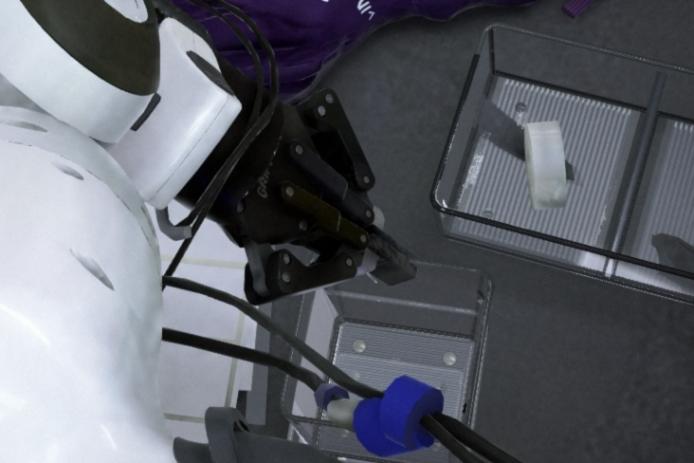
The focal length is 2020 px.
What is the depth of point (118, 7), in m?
0.864
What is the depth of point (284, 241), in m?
1.041
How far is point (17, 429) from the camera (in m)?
0.537
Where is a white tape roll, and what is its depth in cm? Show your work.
Pixel: (549, 138)
Endpoints: (541, 122), (549, 208)
Size in the image = sqrt((549 - 541)^2 + (208 - 122)^2) = 86 px
True size: about 5.2 cm
Depth = focal length * true size / size in the image = 2020 * 5.2 / 86 = 122.1 cm
